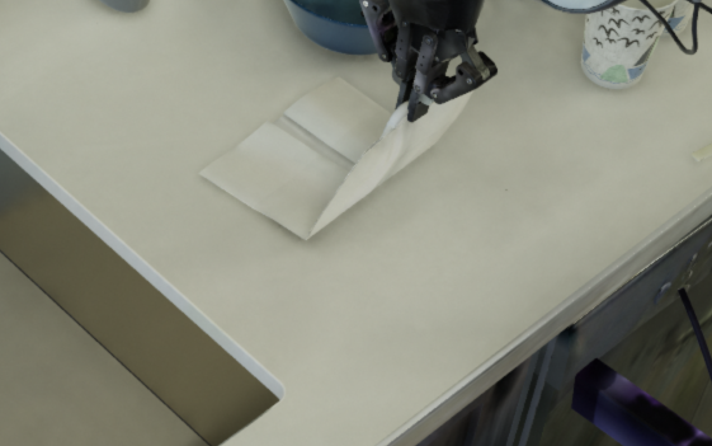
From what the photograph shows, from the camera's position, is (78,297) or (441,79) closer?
(441,79)

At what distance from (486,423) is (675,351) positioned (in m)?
0.302

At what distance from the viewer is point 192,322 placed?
1.781 metres

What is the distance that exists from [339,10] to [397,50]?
0.307 m

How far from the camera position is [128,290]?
1837 millimetres

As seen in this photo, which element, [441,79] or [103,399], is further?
[103,399]

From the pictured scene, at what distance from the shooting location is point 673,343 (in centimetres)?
210.3

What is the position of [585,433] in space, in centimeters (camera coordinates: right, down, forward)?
(22.2, 20.4, 206.8)

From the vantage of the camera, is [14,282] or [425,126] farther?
[14,282]

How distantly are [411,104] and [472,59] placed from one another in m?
0.090

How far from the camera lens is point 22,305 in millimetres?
1949

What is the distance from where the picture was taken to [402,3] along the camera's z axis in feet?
5.417

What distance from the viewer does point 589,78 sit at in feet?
6.537

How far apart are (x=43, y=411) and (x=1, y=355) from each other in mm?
72

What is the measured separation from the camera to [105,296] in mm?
1875

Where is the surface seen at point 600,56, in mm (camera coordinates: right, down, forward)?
(224, -152, 1960)

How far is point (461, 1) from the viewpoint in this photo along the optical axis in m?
1.635

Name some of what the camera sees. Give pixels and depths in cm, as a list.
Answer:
- folded paper towel (306, 158): 187.9 cm
